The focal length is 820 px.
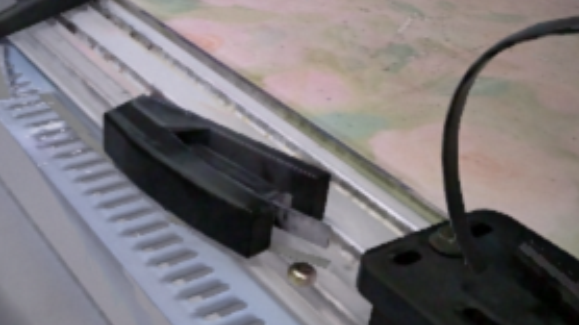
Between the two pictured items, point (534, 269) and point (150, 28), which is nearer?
point (534, 269)

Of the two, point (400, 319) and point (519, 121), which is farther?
point (519, 121)

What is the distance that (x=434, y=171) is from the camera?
38.9 cm

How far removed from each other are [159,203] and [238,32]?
20.4cm

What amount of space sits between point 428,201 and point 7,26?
0.861 feet

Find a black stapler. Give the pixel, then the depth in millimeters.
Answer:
[175,169], 322 millimeters

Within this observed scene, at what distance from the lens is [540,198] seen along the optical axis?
37.9 cm

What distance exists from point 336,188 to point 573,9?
0.310 metres

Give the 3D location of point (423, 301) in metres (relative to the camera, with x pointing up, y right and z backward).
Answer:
(-0.043, 0.041, -0.259)

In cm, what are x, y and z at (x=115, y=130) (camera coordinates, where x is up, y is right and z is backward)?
(1.4, -7.5, -35.0)

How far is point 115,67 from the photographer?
1.550 feet

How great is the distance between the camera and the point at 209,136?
35.6cm

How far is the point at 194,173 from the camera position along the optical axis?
1.051 feet

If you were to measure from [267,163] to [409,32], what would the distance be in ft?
0.765

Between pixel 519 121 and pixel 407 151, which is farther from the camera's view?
pixel 519 121

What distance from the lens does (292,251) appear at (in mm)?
321

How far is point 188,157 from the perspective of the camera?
0.331m

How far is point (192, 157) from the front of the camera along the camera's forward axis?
33.1 centimetres
